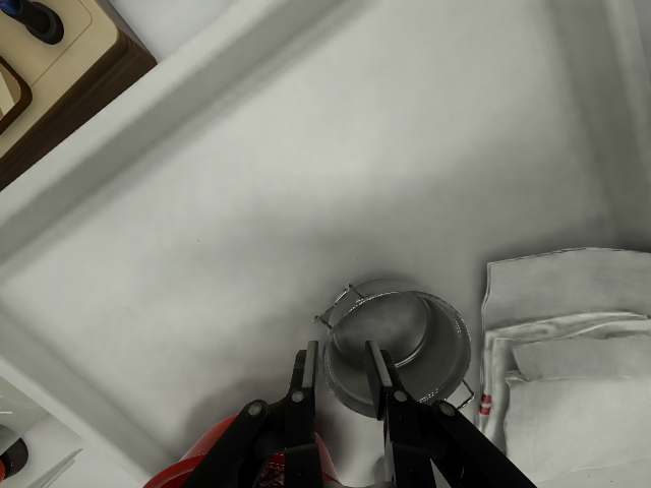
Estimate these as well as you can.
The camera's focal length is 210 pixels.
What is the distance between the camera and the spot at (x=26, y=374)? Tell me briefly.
Somewhere near 0.152m.

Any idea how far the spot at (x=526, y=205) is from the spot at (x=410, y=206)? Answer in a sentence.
They're about 0.089m apart.

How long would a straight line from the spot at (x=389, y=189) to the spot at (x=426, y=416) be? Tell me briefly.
Estimated: 0.130m.

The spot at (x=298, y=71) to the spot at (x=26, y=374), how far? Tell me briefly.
Roughly 0.285m.

